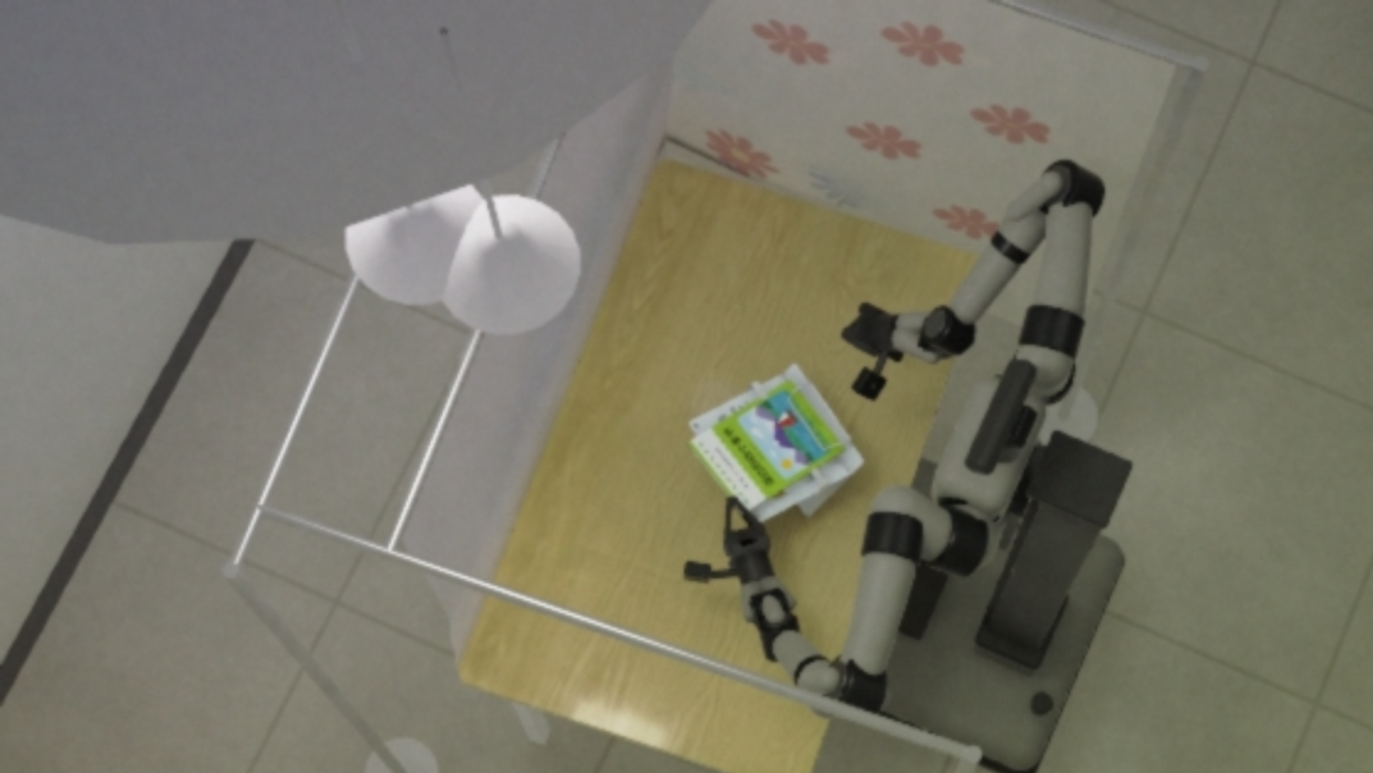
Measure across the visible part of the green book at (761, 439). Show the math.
Actual size ≈ 15.0 cm
Edges: (741, 408), (790, 484)
Size in the image = √((790 - 741)² + (484 - 408)²) = 90 px
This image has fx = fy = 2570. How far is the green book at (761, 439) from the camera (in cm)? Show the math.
Distance from the camera = focal length × actual size / size in the image = 2570 × 15.0 / 90 = 428.3 cm
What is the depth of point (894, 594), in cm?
368.7
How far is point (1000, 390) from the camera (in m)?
3.678
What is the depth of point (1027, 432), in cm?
366.9
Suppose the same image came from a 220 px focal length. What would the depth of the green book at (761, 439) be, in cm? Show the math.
Distance from the camera = focal length × actual size / size in the image = 220 × 15.0 / 90 = 36.7 cm
